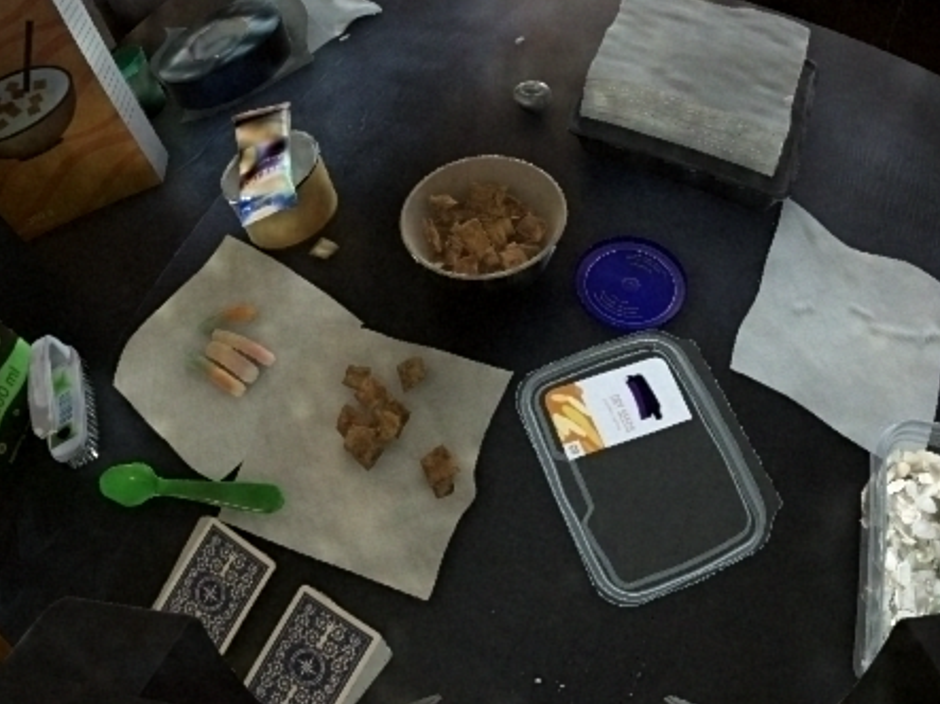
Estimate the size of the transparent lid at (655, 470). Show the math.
Real size ≈ 17.4 cm
Edge pixels: (600, 345), (703, 578)
Size in the image = √((703 − 600)² + (578 − 345)²) = 255 px
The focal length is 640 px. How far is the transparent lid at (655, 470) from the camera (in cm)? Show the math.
Distance = focal length × real size ÷ size in the image = 640 × 17.4 ÷ 255 = 43.7 cm
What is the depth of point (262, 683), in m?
0.354
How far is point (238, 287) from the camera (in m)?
0.463
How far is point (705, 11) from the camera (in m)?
0.480
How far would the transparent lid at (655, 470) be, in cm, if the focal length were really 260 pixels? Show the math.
Distance = focal length × real size ÷ size in the image = 260 × 17.4 ÷ 255 = 17.7 cm
